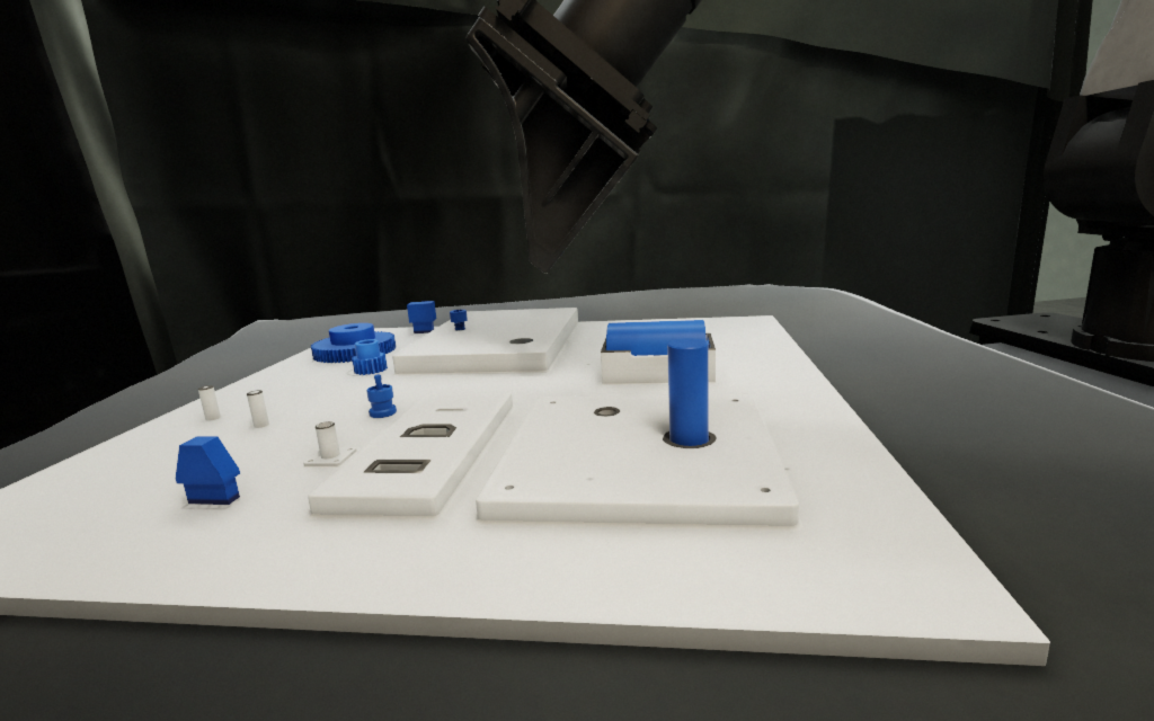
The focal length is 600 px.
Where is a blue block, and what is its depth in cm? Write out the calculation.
Location: (218, 483)
Opposite edges: (207, 436), (207, 504)
Apparent span = 504 - 436 = 68 px
Physical span ≈ 2.8 cm
Depth = focal length · physical span / apparent span = 600 · 2.8 / 68 = 24.7 cm
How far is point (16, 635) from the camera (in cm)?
18.0
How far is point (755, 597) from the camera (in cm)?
16.5
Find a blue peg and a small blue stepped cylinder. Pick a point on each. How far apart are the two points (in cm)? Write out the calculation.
Blue peg: pixel (686, 390), depth ≈ 23.7 cm
Small blue stepped cylinder: pixel (381, 393), depth ≈ 32.0 cm
Gap in the image plane ≈ 14.8 cm
Depth gap = 32.0 - 23.7 = 8.3 cm
Total distance = √(gap in the image plane² + depth gap²) = √(14.8² + 8.3²) = 17.0 cm
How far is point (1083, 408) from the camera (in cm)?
28.7
